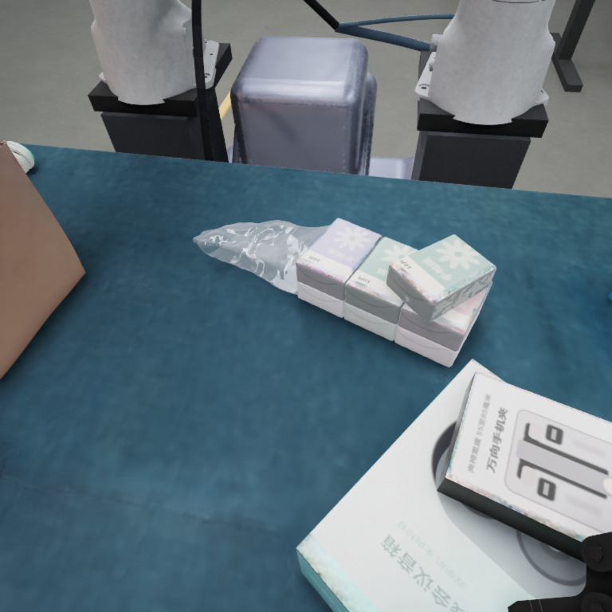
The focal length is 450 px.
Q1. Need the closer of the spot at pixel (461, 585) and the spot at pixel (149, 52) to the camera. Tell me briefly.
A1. Closer: the spot at pixel (461, 585)

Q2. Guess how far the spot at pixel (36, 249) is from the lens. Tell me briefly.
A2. Looks like 41.4cm.

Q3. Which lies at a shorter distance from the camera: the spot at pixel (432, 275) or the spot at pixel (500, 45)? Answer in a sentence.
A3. That would be the spot at pixel (432, 275).

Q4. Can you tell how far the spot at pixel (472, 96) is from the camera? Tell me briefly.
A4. 59.6cm, roughly.

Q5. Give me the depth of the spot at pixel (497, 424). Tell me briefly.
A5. Approximately 24.6cm.

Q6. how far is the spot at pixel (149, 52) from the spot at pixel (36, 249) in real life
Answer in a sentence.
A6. The distance is about 37.5cm.

